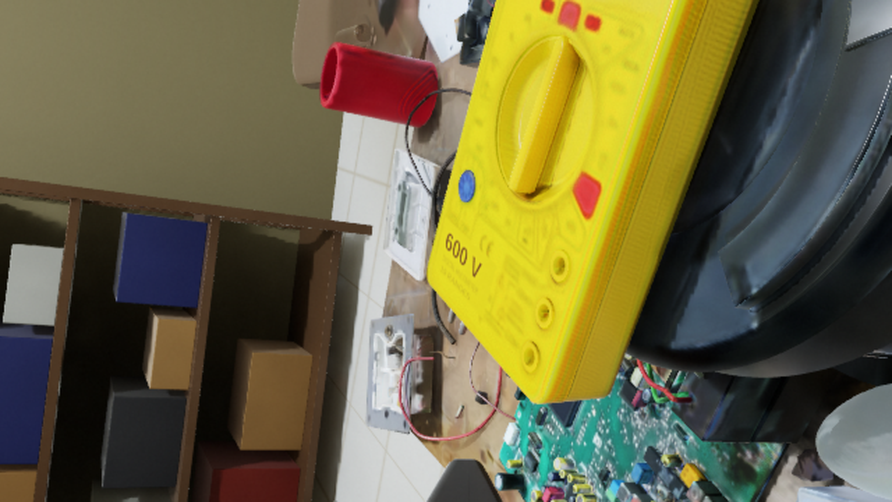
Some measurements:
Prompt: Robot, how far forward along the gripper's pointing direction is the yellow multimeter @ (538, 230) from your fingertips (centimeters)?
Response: Roughly 9.3cm.

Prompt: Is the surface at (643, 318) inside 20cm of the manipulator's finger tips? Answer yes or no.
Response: Yes.

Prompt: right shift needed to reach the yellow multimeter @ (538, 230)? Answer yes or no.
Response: Yes.

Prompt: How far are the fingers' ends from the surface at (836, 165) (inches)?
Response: Roughly 3.6in.

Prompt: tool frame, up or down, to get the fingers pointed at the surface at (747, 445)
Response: Down.

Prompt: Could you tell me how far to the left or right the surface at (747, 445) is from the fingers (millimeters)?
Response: Right 109mm.

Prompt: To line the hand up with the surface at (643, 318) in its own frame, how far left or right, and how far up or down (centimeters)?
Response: Right 4.5cm / down 1.7cm.

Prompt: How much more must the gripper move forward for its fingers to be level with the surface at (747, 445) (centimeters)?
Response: Roughly 15.5cm.

